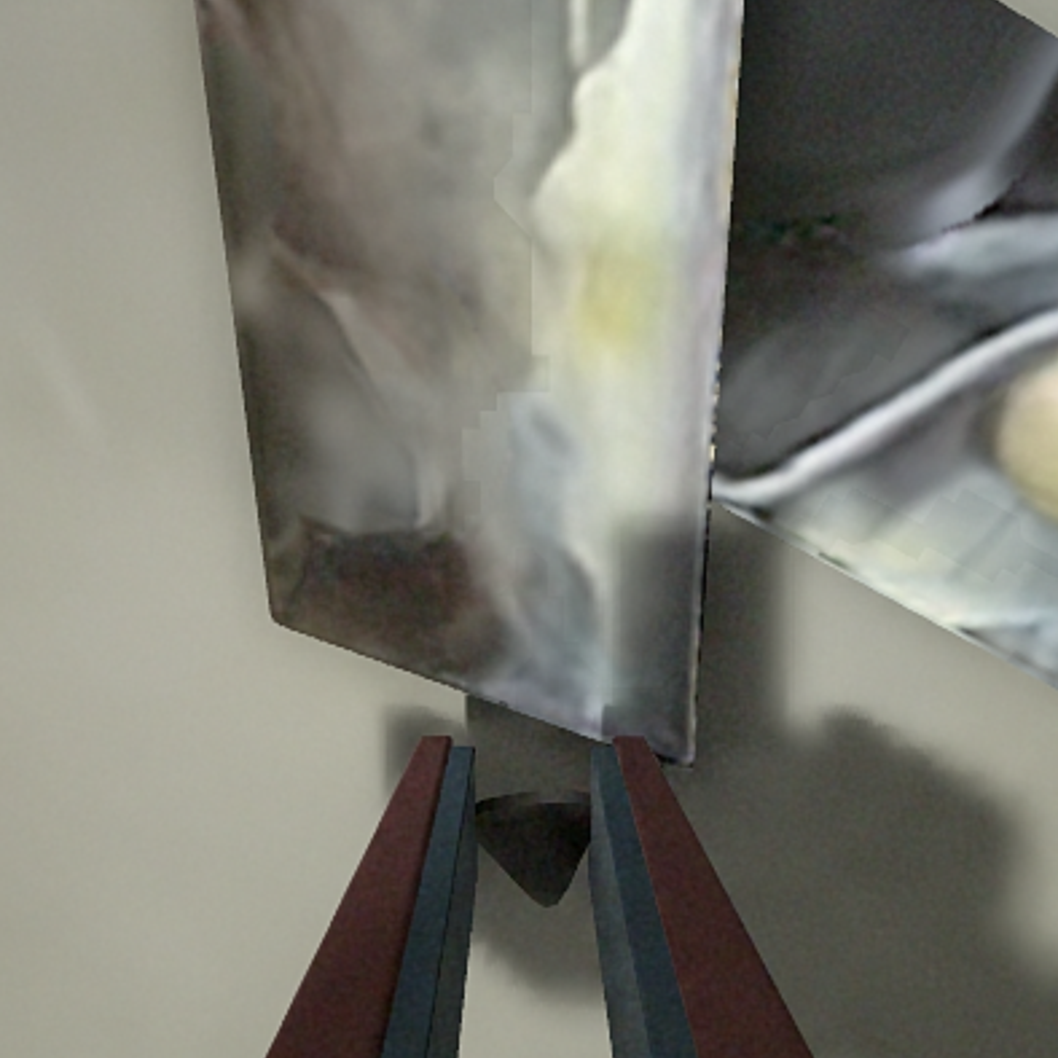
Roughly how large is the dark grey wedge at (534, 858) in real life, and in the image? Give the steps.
Physical size ≈ 1.5 cm
Edges: (534, 792), (534, 899)
Apparent size = 899 - 792 = 107 px
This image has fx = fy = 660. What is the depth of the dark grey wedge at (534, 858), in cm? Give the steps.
Distance from the camera = focal length · physical size / apparent size = 660 · 1.5 / 107 = 9.3 cm
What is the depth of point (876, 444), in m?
0.097
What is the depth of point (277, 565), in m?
0.100
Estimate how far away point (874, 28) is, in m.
0.085
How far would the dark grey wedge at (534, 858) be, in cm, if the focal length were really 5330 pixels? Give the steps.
Distance from the camera = focal length · physical size / apparent size = 5330 · 1.5 / 107 = 74.7 cm
